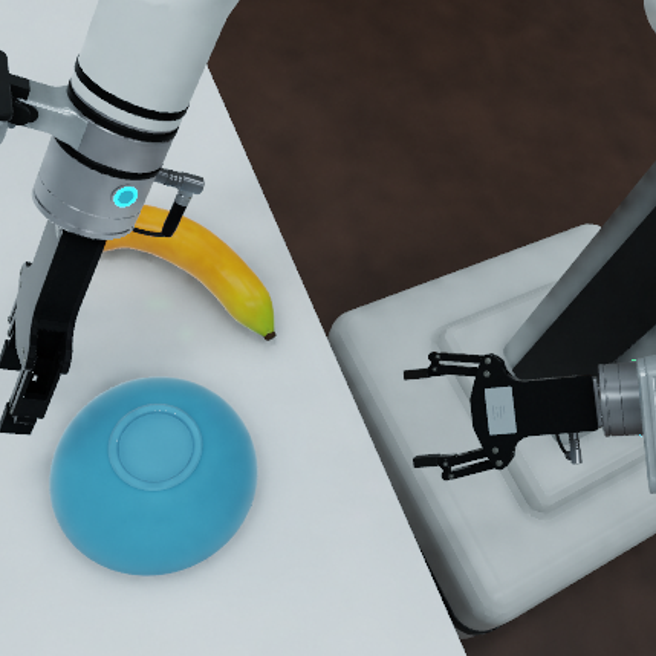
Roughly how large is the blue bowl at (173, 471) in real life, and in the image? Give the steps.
Physical span ≈ 14.0 cm
Edge pixels: (79, 550), (227, 402)
Span in the image = √((227 - 79)² + (550 - 402)²) = 209 px
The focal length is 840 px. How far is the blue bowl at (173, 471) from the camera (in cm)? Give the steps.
Depth = focal length · physical span / span in the image = 840 · 14.0 / 209 = 56.3 cm
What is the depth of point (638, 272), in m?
0.915
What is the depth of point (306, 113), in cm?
178.3
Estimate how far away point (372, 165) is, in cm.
176.3
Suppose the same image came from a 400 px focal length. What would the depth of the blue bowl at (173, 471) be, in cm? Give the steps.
Depth = focal length · physical span / span in the image = 400 · 14.0 / 209 = 26.8 cm
